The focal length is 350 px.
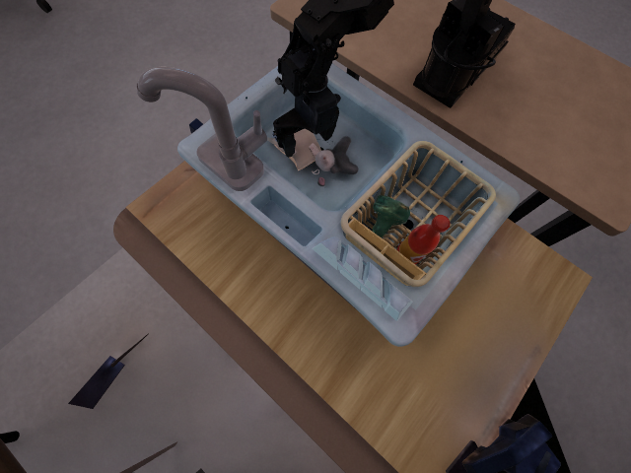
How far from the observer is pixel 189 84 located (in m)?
0.317

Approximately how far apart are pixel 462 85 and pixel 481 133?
9.3cm

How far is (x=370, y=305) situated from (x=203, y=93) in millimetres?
282

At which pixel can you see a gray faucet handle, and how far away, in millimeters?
(247, 142), 424 millimeters

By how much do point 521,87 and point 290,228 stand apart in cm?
56.6

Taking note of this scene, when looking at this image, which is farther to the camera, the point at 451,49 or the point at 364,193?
the point at 451,49

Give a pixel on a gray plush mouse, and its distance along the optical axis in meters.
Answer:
(343,164), 0.517 meters

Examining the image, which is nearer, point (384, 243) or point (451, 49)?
point (384, 243)

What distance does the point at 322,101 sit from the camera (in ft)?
1.334

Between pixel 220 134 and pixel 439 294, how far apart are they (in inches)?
12.10

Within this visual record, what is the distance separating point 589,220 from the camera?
0.610 meters

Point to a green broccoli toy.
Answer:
(385, 219)

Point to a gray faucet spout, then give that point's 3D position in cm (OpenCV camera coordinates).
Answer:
(220, 116), at (-9.4, -11.8, 34.8)

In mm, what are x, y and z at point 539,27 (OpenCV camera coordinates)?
(485, -453, 763)

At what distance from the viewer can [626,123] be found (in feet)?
2.210

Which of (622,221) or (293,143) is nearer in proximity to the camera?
(293,143)

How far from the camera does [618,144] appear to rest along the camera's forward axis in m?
0.654

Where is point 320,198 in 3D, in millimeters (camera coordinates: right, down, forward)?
(8, -56, 520)

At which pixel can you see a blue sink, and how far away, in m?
(309, 206), 0.453 m

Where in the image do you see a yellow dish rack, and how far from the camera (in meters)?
(358, 232), 0.477 meters

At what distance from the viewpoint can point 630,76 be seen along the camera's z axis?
720 mm

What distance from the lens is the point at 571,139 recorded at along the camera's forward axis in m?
0.654

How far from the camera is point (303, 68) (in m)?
0.374
